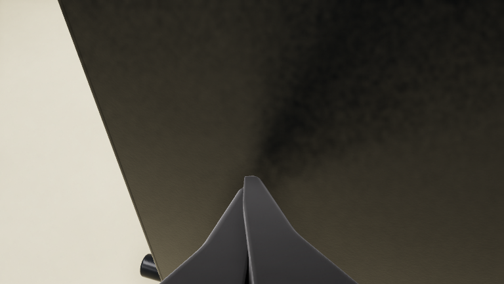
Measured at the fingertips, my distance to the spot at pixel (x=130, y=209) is 126 millimeters.
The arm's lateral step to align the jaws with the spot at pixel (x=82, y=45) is 32 millimeters left.
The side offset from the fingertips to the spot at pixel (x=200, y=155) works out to 11 millimeters left.
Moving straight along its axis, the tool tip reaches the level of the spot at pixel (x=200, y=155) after 7 millimeters.
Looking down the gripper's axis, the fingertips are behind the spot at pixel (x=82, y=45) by 6 millimeters.
